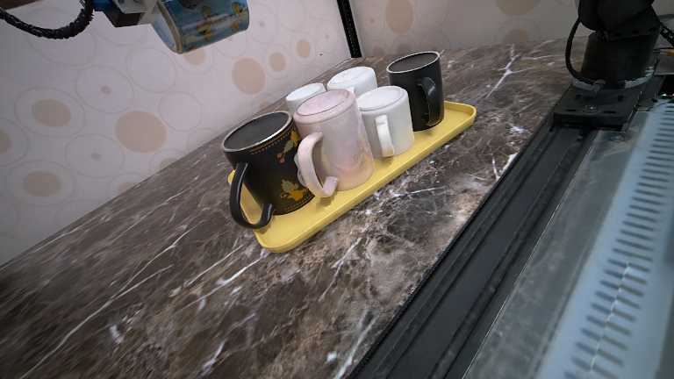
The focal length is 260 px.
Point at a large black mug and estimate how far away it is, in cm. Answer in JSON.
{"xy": [260, 145], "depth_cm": 30.9}
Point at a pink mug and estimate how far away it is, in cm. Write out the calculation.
Location: (339, 146)
Edge pixels: (317, 94), (344, 191)
Apparent size = sqrt((344 - 317)^2 + (191 - 94)^2) = 101 px
Actual size: about 13.8 cm
Distance from the camera = focal length * actual size / apparent size = 260 * 13.8 / 101 = 35.5 cm
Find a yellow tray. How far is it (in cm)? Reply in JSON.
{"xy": [285, 238], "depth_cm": 33.8}
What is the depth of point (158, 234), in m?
0.448
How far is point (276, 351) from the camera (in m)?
0.234
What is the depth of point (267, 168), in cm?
32.7
